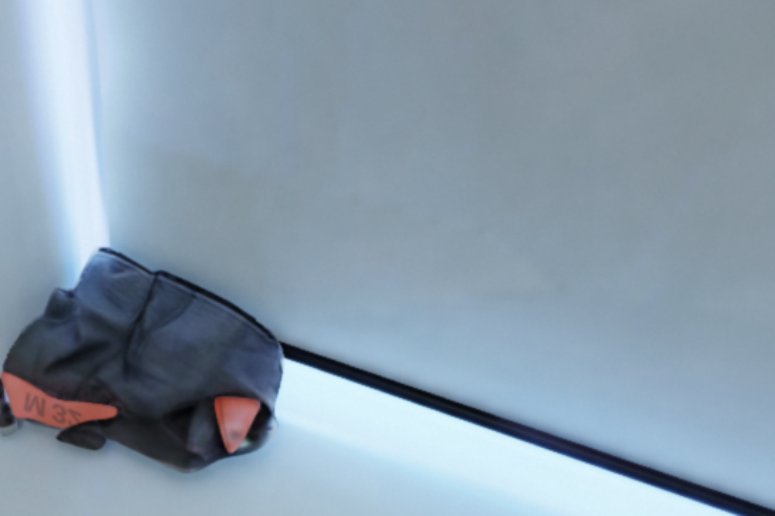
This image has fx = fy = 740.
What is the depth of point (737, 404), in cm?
57.2
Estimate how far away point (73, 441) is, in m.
0.658
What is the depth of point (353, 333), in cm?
68.5
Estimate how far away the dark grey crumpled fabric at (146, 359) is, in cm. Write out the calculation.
Actual size ≈ 24.2 cm
Endpoints: (20, 334), (279, 387)
Size in pixels = √((279 − 20)² + (387 − 334)²) = 264 px
Depth = focal length × actual size / size in pixels = 740 × 24.2 / 264 = 67.8 cm
